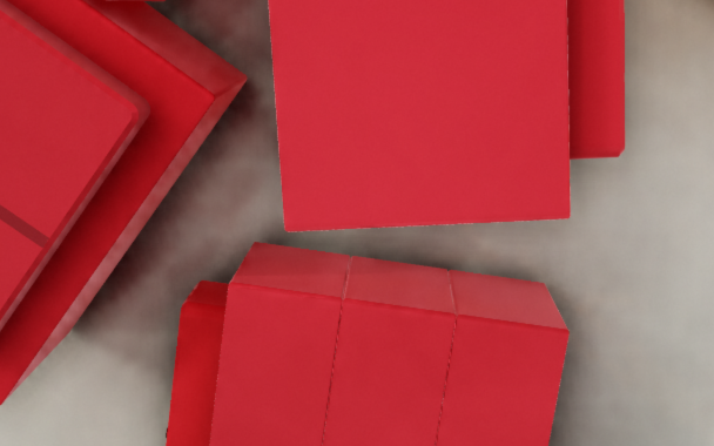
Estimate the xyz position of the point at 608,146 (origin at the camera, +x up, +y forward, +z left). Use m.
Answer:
(0.005, 0.073, -0.017)

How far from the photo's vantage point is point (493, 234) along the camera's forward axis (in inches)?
4.12

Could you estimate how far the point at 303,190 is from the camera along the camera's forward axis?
0.071 m

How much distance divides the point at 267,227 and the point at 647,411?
0.140 ft

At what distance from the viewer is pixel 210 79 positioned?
3.45 inches

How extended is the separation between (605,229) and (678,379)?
17 millimetres

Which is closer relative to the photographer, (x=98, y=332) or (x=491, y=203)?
(x=491, y=203)

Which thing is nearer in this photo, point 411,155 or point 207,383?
point 411,155

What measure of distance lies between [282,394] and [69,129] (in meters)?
0.029

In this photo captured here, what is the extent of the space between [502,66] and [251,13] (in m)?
0.039

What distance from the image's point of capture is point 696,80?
10.1 cm

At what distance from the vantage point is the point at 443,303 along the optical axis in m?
0.092

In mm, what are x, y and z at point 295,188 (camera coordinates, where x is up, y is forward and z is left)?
(2, 71, 4)

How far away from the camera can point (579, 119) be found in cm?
7.3

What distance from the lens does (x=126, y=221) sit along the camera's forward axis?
0.085 metres

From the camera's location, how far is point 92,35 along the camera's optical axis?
8.2 cm

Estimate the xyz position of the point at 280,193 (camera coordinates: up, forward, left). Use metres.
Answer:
(0.003, 0.105, 0.007)

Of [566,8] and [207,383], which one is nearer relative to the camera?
[566,8]

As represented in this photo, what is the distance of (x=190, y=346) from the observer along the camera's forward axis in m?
0.094

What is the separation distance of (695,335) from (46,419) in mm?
66

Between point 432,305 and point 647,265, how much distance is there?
2.6 centimetres
